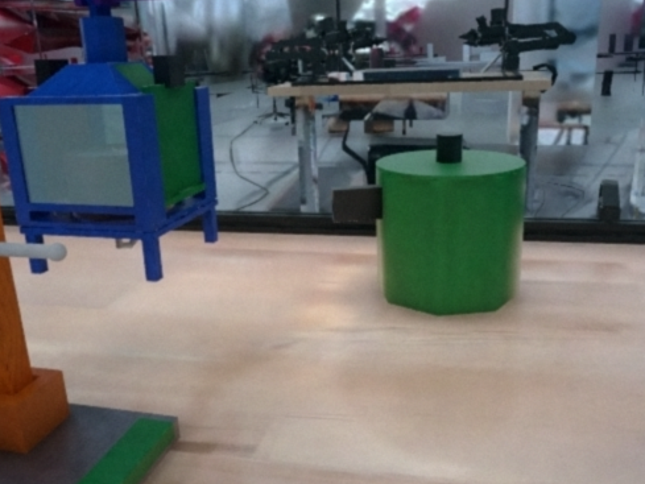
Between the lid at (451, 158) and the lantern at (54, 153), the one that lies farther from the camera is the lid.
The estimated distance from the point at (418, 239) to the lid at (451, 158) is 2.6 in.
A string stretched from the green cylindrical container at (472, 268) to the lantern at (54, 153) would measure 10.6 in.
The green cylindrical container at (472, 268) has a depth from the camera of 16.7 in.
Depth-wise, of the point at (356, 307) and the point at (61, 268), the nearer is the point at (356, 307).
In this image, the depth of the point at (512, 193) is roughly 16.7 in.
